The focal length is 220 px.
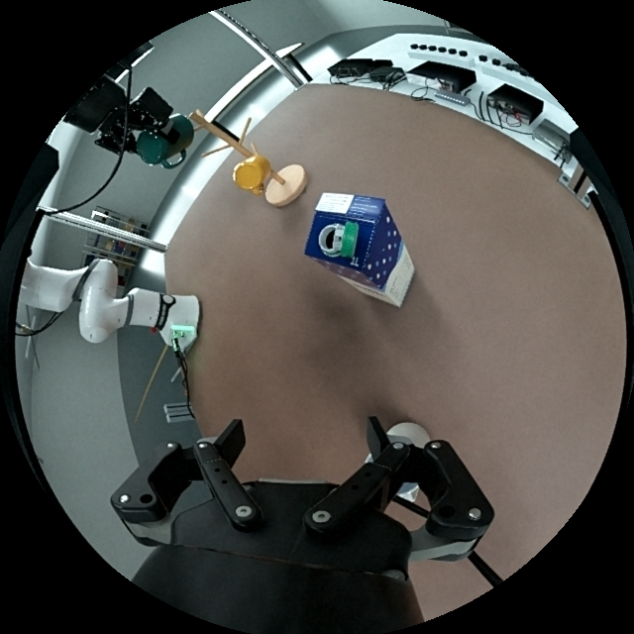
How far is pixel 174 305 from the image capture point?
59.8 centimetres

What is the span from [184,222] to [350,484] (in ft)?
4.095

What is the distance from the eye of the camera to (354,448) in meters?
0.355

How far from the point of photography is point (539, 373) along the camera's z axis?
0.211 m

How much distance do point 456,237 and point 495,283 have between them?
0.340 feet

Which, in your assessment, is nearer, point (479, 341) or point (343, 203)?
point (343, 203)

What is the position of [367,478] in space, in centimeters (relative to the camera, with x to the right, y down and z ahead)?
(1.9, 6.1, 6.7)

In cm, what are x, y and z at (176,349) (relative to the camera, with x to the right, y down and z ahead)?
(-45.5, 10.5, 62.1)

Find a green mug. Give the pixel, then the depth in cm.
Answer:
(153, 142), 18.7 cm

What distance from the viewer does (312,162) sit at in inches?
20.23

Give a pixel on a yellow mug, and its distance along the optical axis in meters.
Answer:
(256,173), 0.390 meters

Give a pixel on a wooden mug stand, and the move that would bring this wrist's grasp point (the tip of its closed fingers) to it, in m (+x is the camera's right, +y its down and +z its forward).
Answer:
(281, 189), offset (-0.086, -0.419, 0.375)

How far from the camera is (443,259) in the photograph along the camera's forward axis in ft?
1.056

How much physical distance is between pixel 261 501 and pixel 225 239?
74.5 cm

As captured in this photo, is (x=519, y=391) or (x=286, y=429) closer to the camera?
(x=519, y=391)

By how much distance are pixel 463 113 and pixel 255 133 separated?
0.860 metres

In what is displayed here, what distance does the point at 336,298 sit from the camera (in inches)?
16.52

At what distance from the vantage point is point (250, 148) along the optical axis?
2.404 ft

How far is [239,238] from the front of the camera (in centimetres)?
62.3
